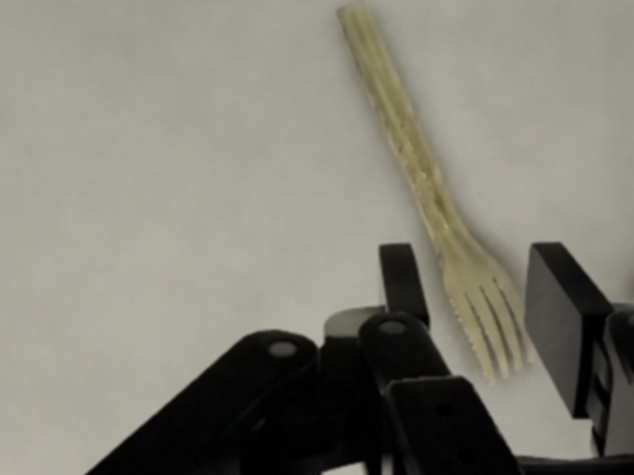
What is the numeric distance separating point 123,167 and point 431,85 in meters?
0.12

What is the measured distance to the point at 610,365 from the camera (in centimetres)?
12.3

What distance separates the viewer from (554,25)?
0.28 m

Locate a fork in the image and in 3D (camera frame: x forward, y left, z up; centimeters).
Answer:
(470, 269), at (27.0, -5.6, -1.1)

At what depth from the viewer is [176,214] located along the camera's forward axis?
258 mm

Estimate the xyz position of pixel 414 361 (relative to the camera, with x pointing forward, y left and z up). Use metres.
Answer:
(0.112, -0.015, -0.019)

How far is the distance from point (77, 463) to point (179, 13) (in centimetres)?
15.6

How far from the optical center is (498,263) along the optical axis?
0.27m

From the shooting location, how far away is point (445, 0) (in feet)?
0.90

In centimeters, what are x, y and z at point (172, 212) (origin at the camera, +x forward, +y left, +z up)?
(25.7, 4.9, 0.8)

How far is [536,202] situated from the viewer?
0.29 m

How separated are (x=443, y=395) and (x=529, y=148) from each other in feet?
0.68

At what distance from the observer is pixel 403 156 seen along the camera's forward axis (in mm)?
272

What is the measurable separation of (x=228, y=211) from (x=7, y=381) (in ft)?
0.30

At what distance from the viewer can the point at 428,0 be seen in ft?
0.90
